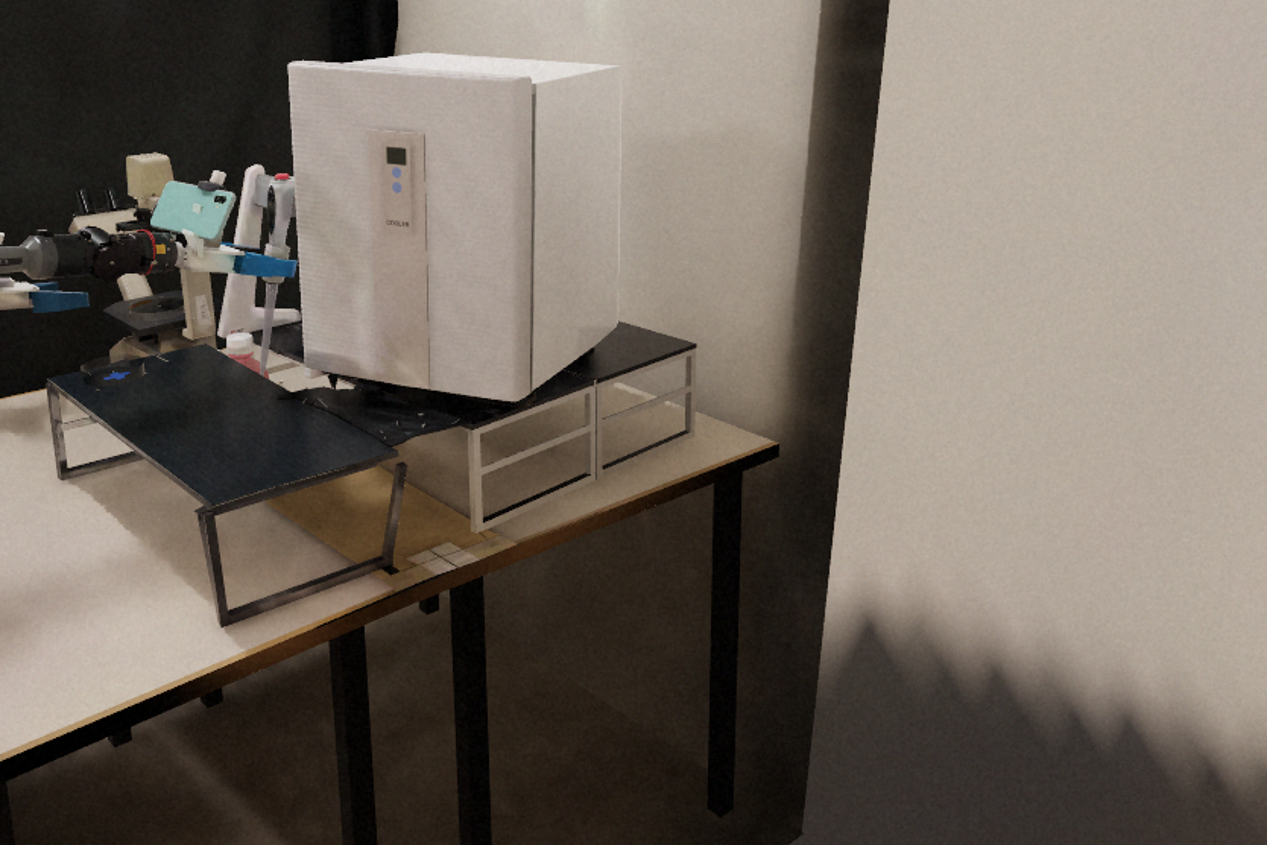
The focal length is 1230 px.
What's the white incubator seen at <451, 158>'s width? Round it. Write numbers in words. -> Forty-nine centimetres
